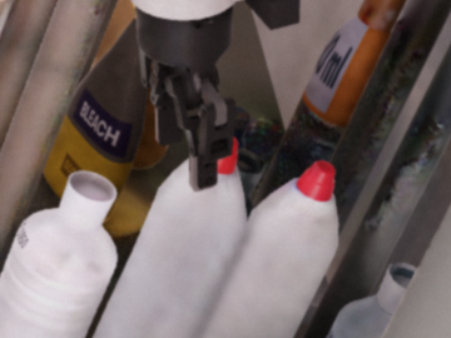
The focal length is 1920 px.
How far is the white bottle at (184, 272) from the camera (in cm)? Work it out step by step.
True size ≈ 8.6 cm
Opposite edges: (132, 250), (217, 287)
Size in the image = √((217 - 132)² + (287 - 250)²) = 93 px
Depth = focal length × true size / size in the image = 1920 × 8.6 / 93 = 177.5 cm
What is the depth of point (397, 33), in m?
1.89
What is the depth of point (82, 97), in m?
1.96
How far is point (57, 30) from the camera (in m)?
1.70
